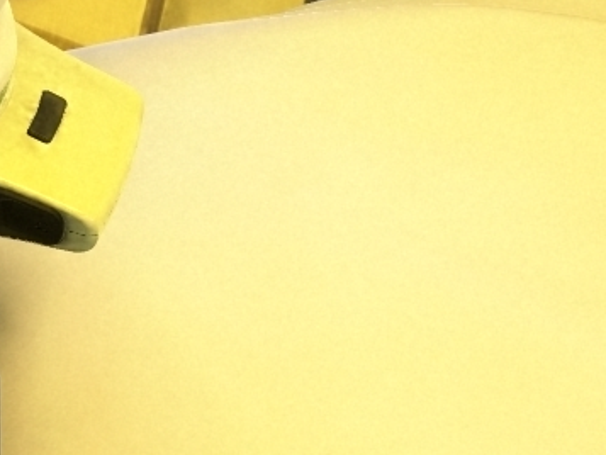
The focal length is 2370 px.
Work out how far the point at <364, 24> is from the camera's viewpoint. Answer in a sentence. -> From the lens, the point at <364, 24> is about 40.7 inches away.
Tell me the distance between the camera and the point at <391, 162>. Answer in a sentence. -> The point at <391, 162> appears at a camera distance of 39.0 inches.
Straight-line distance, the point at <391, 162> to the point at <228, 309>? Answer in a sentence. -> distance from the point at <391, 162> to the point at <228, 309> is roughly 4.5 inches
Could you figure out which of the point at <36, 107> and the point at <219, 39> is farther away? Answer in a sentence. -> Ranking the point at <36, 107> and the point at <219, 39> by depth, the farther comes out as the point at <219, 39>.
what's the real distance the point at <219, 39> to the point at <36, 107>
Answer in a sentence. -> As the crow flies, the point at <219, 39> to the point at <36, 107> is 9.4 inches.
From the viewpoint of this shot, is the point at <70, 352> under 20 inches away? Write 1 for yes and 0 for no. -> 0
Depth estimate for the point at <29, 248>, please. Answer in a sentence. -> From the look of it, the point at <29, 248> is 36.6 inches from the camera.
